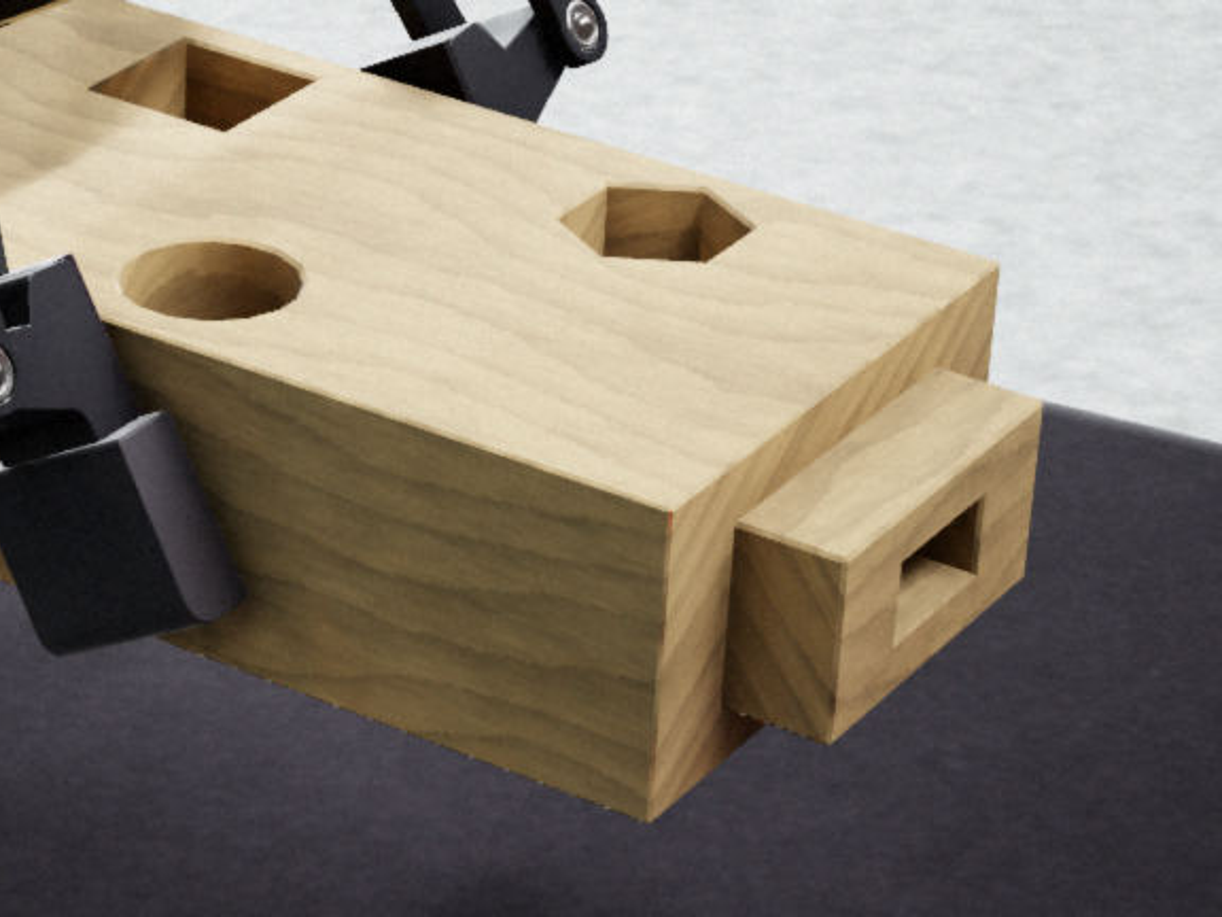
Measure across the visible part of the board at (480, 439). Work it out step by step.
Actual span ≈ 8.1 cm
Opposite edges: (104, 327), (1001, 595)
Span in the image = √((1001 - 104)² + (595 - 327)²) = 936 px
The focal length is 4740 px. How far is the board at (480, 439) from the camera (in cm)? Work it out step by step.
Distance = focal length × actual span / span in the image = 4740 × 8.1 / 936 = 41.0 cm
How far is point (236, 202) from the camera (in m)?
0.429
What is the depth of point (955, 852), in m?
0.482
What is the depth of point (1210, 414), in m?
2.243
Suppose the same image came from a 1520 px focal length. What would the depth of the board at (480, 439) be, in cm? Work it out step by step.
Distance = focal length × actual span / span in the image = 1520 × 8.1 / 936 = 13.2 cm
